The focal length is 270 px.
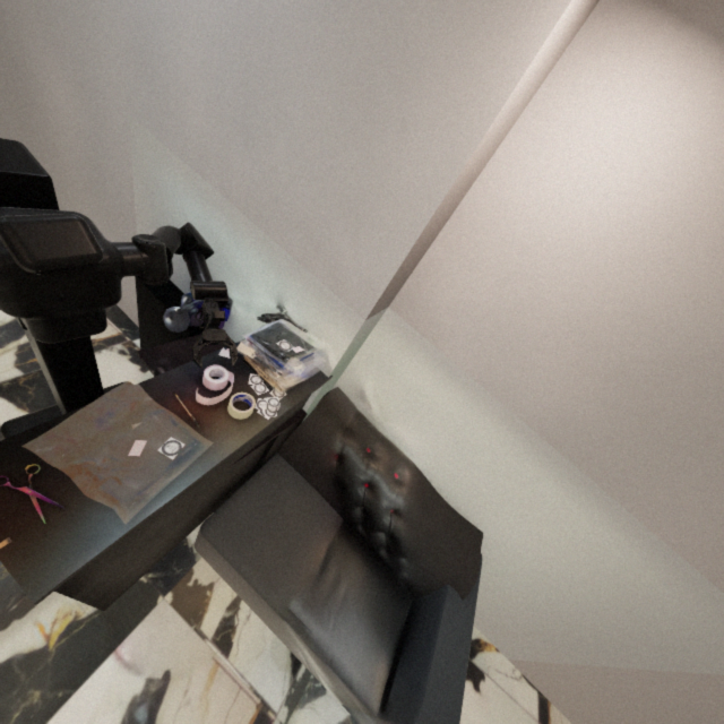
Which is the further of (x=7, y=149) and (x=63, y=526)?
(x=7, y=149)

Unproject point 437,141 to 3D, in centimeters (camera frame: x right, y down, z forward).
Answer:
(21.3, -62.3, 77.3)

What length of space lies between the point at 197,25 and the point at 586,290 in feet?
5.467

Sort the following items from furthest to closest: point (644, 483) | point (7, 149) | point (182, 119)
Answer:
point (182, 119), point (644, 483), point (7, 149)

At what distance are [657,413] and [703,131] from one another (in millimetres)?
829

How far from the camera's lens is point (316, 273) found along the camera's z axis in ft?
3.826

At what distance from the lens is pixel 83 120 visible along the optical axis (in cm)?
154.1

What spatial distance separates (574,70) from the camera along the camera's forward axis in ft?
2.451

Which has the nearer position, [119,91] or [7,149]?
[7,149]

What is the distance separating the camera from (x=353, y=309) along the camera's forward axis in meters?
1.146

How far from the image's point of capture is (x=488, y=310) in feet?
3.619

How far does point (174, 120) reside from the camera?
1213 mm

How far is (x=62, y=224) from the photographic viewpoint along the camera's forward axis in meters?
0.625

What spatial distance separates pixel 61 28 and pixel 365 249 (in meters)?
1.939

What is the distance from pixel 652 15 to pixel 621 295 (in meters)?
0.674

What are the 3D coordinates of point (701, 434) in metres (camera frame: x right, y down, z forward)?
(1.153, 0.247, 0.926)

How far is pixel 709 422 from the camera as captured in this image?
903 mm

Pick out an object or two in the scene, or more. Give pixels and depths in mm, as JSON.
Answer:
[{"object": "bagged garment", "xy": [284, 341], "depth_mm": 1215}, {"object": "translucent plastic bag", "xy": [126, 421], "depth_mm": 854}]
